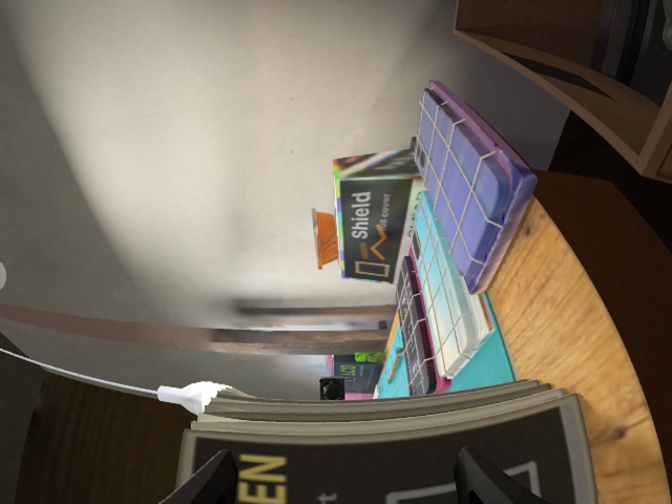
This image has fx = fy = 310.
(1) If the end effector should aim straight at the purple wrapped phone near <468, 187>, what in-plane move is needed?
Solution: right 8.0 cm and up 8.0 cm
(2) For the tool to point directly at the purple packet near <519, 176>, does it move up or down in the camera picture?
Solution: up
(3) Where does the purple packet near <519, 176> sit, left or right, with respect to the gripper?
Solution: right
